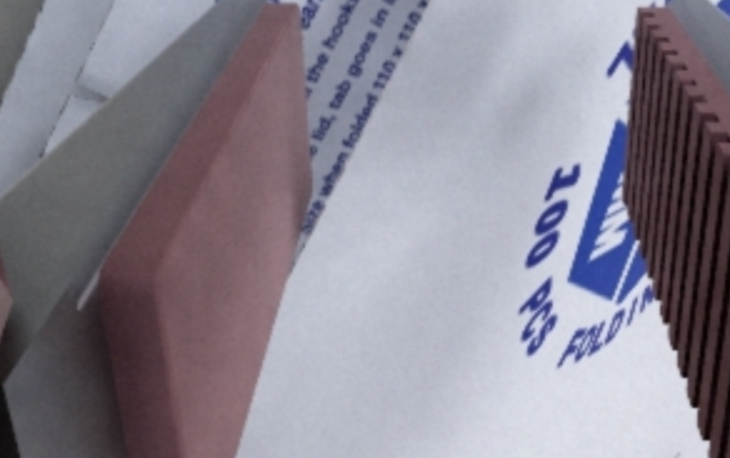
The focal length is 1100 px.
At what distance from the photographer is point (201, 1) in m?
0.131

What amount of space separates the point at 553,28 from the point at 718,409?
0.187ft

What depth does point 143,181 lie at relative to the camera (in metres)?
0.066

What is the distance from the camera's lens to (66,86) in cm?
12.7

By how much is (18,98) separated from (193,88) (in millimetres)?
50

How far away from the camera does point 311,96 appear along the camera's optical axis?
0.493 feet

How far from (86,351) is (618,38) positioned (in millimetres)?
90

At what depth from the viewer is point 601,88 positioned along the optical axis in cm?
13.1

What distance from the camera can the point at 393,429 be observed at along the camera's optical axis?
0.443ft

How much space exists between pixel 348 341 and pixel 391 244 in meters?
0.012

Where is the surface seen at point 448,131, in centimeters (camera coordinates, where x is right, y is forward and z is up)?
(0.8, 10.9, 1.0)

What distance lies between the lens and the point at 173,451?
0.195 ft

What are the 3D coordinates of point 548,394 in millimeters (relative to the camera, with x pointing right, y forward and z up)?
(30, 174, -27)

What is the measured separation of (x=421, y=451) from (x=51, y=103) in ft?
0.206

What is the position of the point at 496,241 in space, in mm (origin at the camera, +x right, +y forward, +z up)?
(16, 130, -1)

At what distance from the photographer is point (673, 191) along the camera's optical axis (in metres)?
0.084

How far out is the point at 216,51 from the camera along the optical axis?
8.9cm
